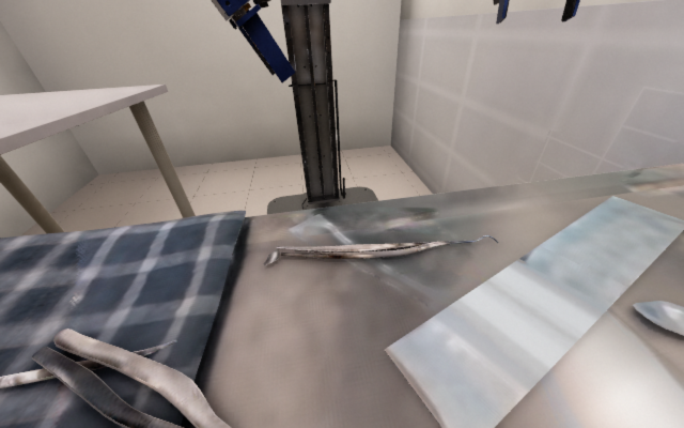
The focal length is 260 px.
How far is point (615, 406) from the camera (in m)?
0.11
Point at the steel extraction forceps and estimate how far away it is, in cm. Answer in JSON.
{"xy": [180, 392], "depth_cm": 11.5}
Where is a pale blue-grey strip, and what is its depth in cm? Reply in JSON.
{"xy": [670, 318], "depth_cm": 14.3}
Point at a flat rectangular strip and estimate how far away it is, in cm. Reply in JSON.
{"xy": [530, 309], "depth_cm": 15.2}
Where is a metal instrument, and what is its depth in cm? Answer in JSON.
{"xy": [424, 246], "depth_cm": 19.4}
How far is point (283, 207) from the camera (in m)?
1.22
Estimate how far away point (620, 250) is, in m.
0.18
